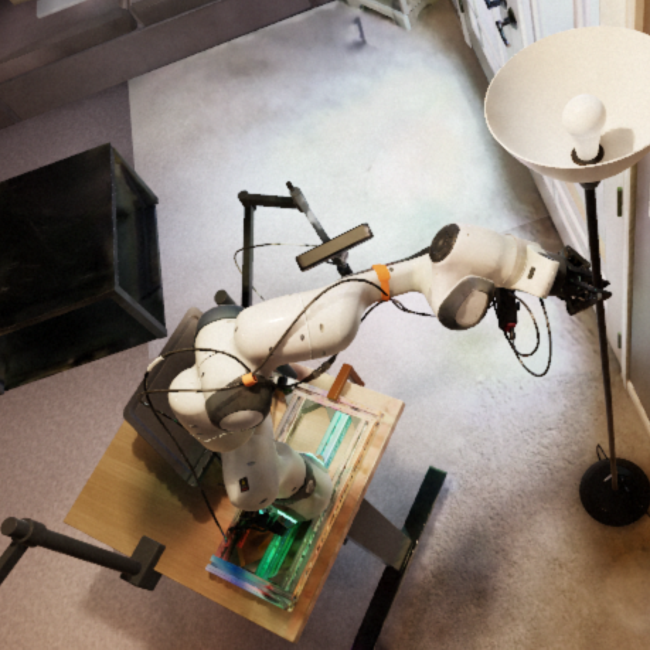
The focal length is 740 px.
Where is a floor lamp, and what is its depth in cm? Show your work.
Pixel: (545, 101)
Opposite edges: (484, 100), (631, 165)
Apparent span = sqrt((631 - 484)^2 + (165 - 100)^2) = 161 px
Actual span ≈ 21.3 cm
Depth = focal length * actual span / apparent span = 740 * 21.3 / 161 = 97.9 cm
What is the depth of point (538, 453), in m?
2.51
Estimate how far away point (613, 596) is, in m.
2.25
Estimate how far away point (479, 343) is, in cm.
276.5
